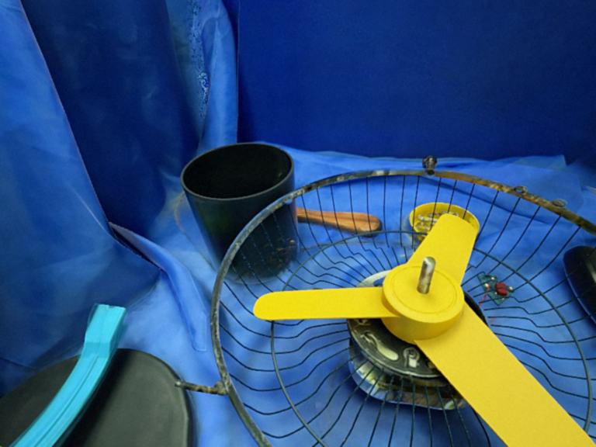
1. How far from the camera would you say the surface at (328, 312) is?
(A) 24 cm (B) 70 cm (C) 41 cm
(A)
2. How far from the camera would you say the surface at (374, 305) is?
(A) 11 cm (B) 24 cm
(B)
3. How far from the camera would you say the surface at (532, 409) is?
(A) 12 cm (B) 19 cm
(B)
